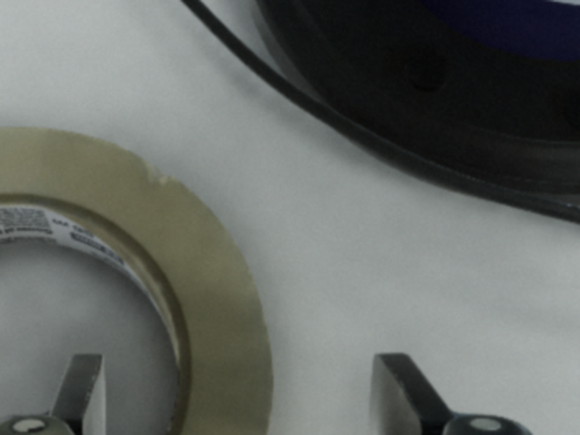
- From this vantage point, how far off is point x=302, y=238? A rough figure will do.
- That's 9 in.
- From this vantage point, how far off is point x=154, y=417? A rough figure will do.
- That's 8 in.
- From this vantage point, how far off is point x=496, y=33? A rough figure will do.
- That's 9 in.
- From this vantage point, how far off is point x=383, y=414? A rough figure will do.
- That's 6 in.
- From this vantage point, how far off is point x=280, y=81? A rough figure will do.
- That's 9 in.
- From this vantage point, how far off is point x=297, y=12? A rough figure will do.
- That's 9 in.
